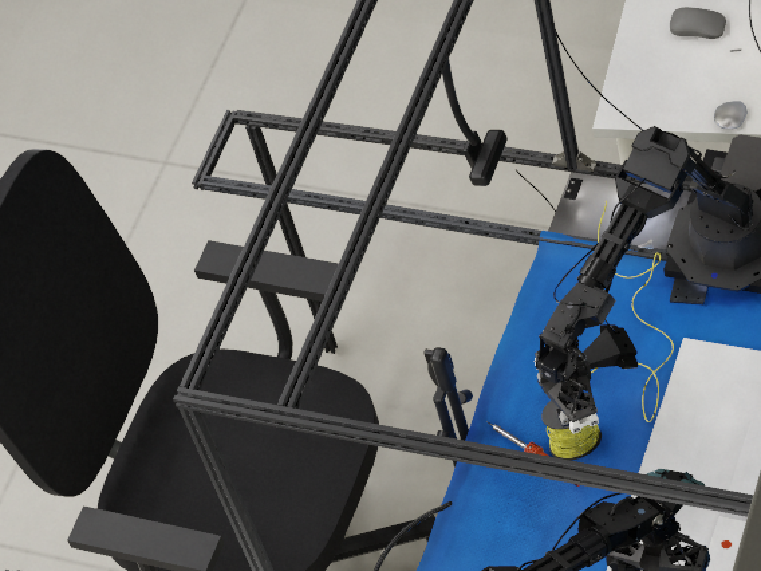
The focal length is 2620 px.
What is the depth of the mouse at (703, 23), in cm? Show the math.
True size ≈ 10.3 cm
Opposite edges: (669, 20), (725, 25)
Size in pixels = √((725 - 669)² + (25 - 20)²) = 56 px
Distance = focal length × true size / size in pixels = 2620 × 10.3 / 56 = 481.9 cm
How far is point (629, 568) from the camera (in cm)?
392.3
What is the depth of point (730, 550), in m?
4.119
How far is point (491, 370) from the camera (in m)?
4.440
